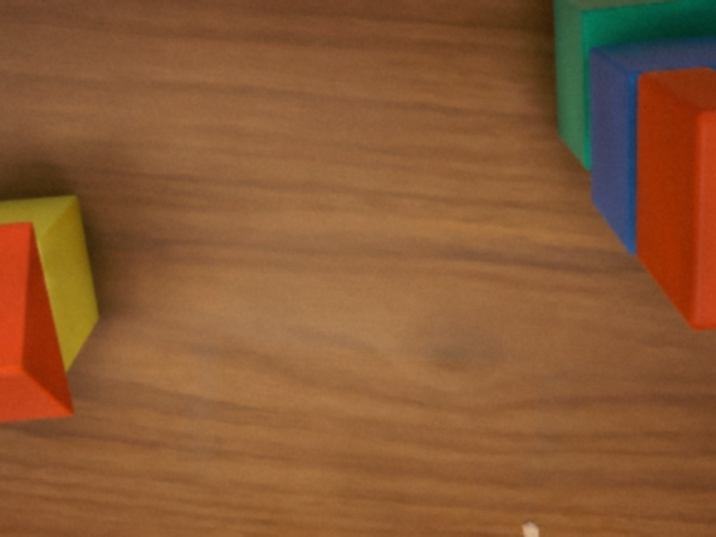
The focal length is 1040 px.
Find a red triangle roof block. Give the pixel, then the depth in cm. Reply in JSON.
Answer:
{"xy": [2, 345], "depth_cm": 17.9}

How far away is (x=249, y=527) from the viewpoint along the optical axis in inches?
9.75

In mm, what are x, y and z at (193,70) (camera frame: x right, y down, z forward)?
(-33, -40, 210)

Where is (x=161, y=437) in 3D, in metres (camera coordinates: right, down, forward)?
(-0.045, 0.039, 0.239)

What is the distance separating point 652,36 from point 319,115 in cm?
6.9

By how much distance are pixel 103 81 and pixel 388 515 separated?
119 millimetres

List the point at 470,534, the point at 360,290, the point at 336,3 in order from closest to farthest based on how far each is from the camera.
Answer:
the point at 336,3, the point at 360,290, the point at 470,534

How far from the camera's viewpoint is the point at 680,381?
0.768 feet

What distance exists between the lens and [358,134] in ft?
0.70

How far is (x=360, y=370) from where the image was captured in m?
0.23

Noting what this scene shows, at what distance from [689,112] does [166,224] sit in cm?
12.5

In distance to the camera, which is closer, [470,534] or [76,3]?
[76,3]

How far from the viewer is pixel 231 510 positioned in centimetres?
24.6

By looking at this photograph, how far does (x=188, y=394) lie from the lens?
23.6 centimetres

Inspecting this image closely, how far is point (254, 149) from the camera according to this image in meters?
0.22

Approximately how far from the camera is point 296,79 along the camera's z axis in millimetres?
211

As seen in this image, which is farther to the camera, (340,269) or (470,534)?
(470,534)
